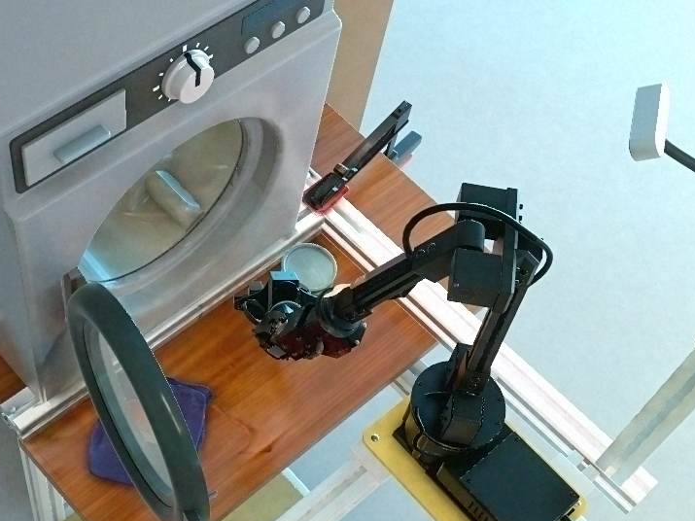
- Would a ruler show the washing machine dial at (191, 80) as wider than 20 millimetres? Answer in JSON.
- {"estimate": true}
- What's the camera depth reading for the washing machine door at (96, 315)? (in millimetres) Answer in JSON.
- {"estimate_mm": 969}
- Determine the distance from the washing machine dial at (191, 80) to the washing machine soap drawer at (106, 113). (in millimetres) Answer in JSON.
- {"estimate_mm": 81}
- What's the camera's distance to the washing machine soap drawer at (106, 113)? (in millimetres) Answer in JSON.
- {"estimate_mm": 939}
